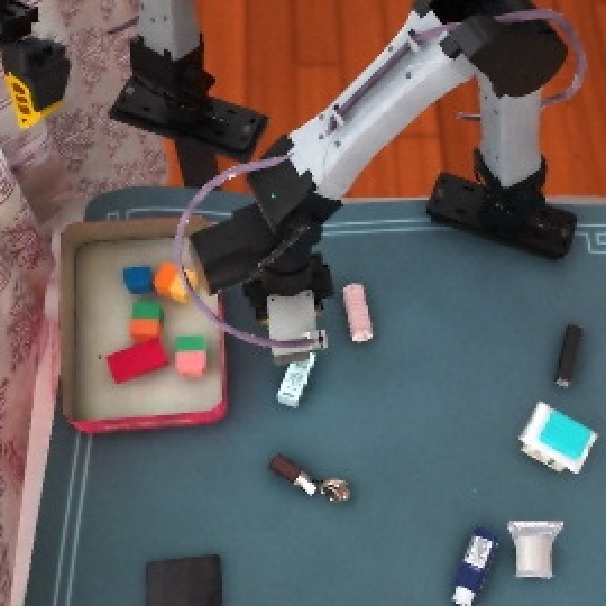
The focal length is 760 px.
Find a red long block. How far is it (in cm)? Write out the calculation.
Location: (151, 357)
Endpoints: (110, 371), (163, 350)
Size in the image = √((163 − 110)² + (371 − 350)²) = 57 px
Actual size ≈ 6.6 cm
Distance from the camera = focal length × actual size / size in the image = 760 × 6.6 / 57 = 88.0 cm
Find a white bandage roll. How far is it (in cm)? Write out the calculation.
Location: (533, 553)
Endpoints: (536, 523), (536, 576)
Size in the image = 576 − 523 = 53 px
Actual size ≈ 6.0 cm
Distance from the camera = focal length × actual size / size in the image = 760 × 6.0 / 53 = 86.0 cm
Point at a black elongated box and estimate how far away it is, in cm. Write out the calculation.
Location: (573, 333)
Endpoints: (561, 385), (575, 325)
Size in the image = √((575 − 561)² + (385 − 325)²) = 62 px
Actual size ≈ 8.3 cm
Distance from the camera = focal length × actual size / size in the image = 760 × 8.3 / 62 = 101.7 cm
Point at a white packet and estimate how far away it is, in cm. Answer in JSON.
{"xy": [537, 423], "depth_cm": 88.2}
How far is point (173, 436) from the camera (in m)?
0.91
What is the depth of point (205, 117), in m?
1.05
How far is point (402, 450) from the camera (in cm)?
92.4
